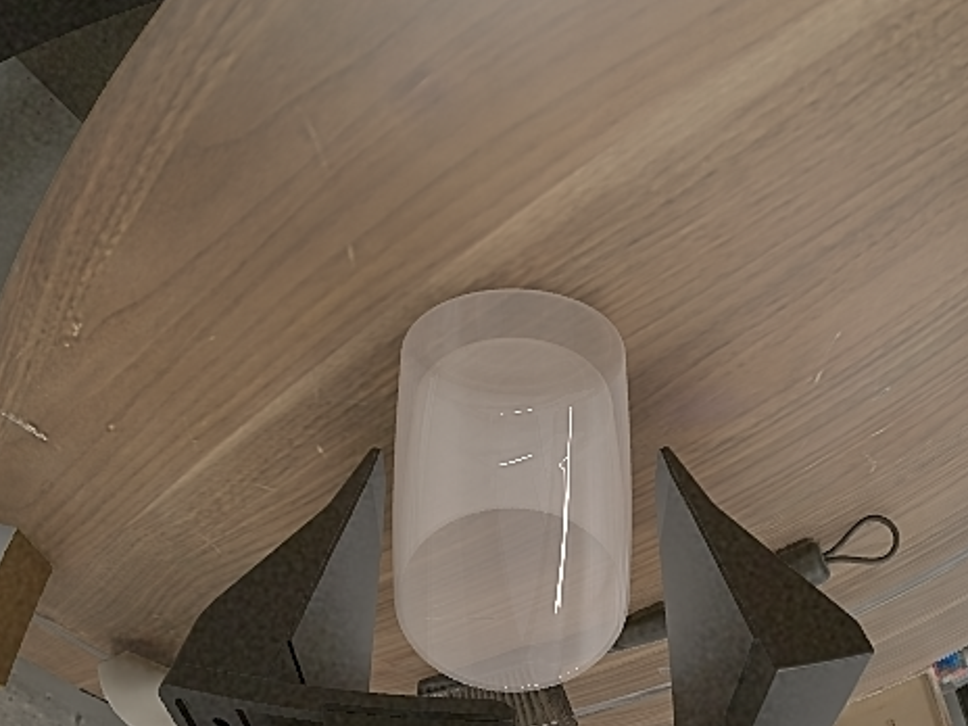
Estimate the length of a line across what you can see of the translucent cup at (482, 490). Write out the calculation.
True size ~ 6.4 cm
Edge pixels: (392, 490), (631, 490)
Size in pixels = 631 - 392 = 239 px
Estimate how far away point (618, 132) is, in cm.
14.7
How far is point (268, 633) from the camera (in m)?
0.092
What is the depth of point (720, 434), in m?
0.218
